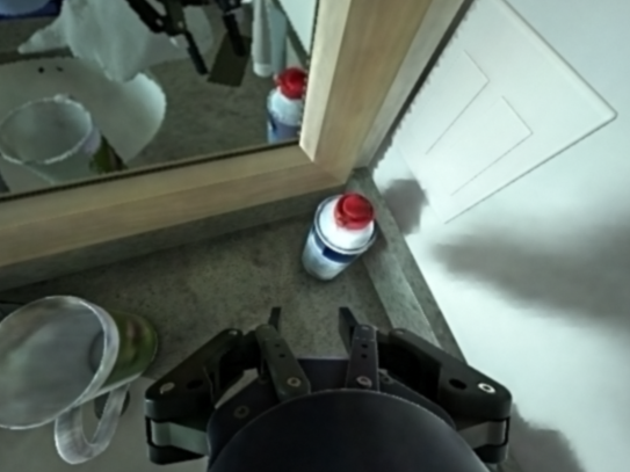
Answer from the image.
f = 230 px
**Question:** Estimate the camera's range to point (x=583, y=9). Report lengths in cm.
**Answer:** 12.9

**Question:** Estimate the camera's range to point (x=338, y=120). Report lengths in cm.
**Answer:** 19.7

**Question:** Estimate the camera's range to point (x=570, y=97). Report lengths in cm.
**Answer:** 13.6

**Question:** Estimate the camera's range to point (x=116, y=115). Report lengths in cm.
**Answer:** 13.9

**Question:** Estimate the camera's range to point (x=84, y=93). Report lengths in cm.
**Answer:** 12.3

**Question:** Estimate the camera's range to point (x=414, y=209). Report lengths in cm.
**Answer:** 25.8

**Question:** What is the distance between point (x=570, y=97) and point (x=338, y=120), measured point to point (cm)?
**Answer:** 12.9

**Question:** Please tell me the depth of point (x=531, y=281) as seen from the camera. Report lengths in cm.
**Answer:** 17.2

